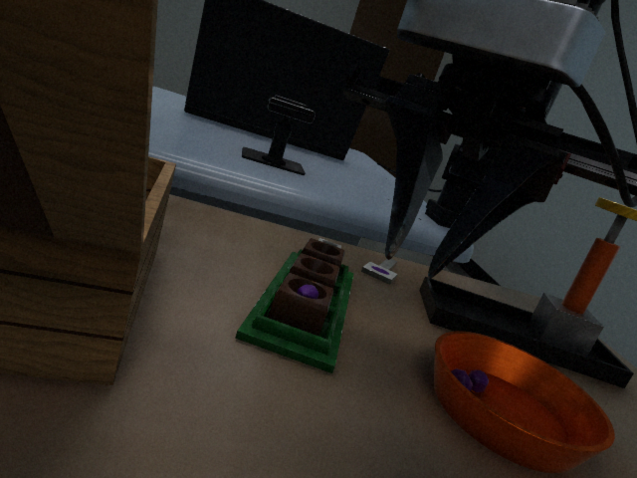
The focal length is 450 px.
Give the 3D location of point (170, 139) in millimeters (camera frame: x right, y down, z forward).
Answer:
(-225, -151, 682)

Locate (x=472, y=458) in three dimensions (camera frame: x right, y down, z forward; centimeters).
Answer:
(7.1, 10.1, 20.4)

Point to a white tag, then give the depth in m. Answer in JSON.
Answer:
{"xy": [381, 272], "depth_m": 0.391}

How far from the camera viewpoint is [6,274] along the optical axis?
0.15 metres

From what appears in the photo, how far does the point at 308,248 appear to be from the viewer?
0.32 meters

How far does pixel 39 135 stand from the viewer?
0.10 m

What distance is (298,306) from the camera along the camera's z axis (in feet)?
0.79

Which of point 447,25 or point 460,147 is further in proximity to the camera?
point 460,147

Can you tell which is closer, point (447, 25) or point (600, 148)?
point (447, 25)

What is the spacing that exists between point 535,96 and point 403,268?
9.81 inches

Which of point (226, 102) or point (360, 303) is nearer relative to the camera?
point (360, 303)

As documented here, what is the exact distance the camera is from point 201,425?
0.17 meters

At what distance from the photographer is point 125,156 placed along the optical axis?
0.330ft

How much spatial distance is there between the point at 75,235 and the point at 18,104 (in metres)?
0.07

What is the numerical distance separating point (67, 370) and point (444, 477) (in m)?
0.16

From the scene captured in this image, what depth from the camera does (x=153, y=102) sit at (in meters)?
0.98

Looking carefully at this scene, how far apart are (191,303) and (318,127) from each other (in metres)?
0.82

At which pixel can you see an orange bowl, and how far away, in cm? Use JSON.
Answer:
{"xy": [520, 405], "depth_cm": 25.2}

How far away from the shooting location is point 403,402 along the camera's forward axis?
0.23 metres
